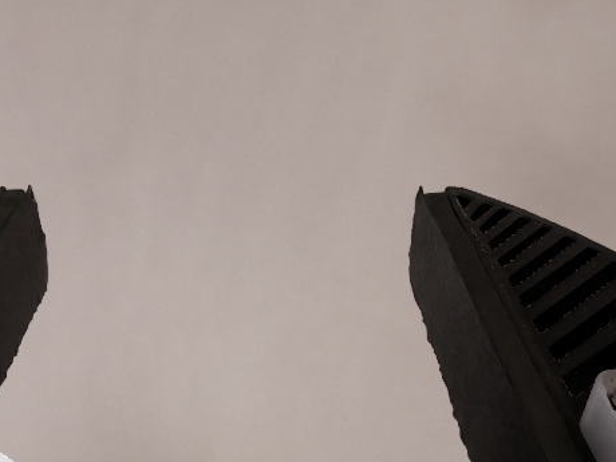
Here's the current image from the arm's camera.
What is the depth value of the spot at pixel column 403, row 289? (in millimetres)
245 millimetres

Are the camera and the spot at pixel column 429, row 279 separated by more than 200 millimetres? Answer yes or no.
no

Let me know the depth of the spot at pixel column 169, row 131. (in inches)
8.8 inches

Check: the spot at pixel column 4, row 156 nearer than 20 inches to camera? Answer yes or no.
yes

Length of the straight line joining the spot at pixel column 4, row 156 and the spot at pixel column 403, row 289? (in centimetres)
15.9 centimetres

